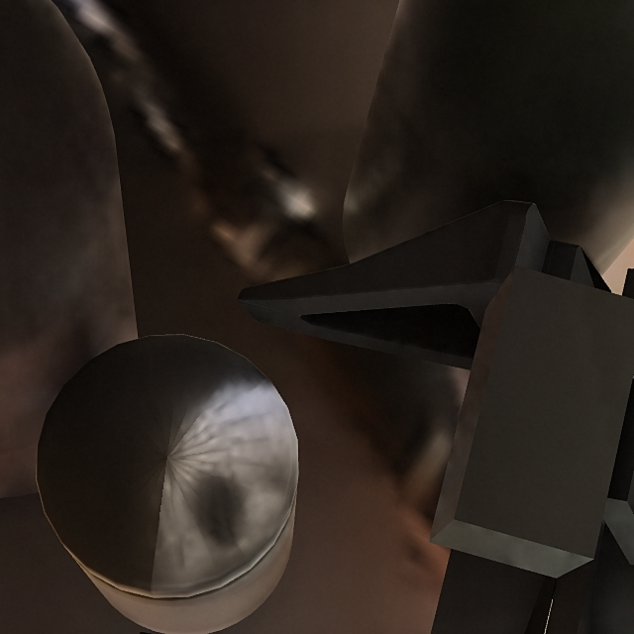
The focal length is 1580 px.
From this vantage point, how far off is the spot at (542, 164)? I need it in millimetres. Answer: The spot at (542, 164) has a depth from the camera of 333 mm.
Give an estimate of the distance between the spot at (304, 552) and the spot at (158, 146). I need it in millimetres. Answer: The real-world distance between the spot at (304, 552) and the spot at (158, 146) is approximately 133 mm.
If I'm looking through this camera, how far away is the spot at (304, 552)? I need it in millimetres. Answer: The depth of the spot at (304, 552) is 458 mm.
